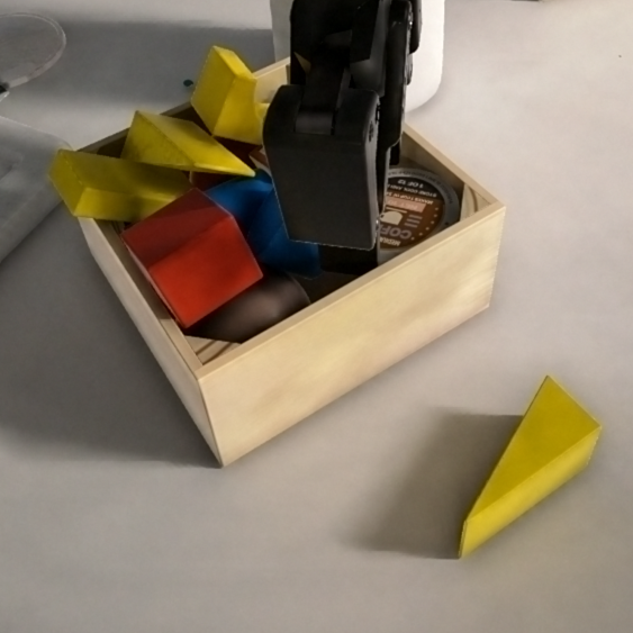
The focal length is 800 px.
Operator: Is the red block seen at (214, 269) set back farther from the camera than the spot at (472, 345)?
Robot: no
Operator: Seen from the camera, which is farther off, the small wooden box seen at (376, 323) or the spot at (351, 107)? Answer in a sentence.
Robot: Between the spot at (351, 107) and the small wooden box seen at (376, 323), the one that lies farther from the camera is the small wooden box seen at (376, 323).
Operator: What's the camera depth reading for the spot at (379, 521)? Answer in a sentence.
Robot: The spot at (379, 521) is at a depth of 29.5 cm.
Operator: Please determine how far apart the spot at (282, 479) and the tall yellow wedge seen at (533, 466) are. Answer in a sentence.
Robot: The spot at (282, 479) and the tall yellow wedge seen at (533, 466) are 9.0 cm apart.
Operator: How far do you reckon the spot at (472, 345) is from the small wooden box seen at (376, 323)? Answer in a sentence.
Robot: The spot at (472, 345) and the small wooden box seen at (376, 323) sit about 5.6 cm from each other.
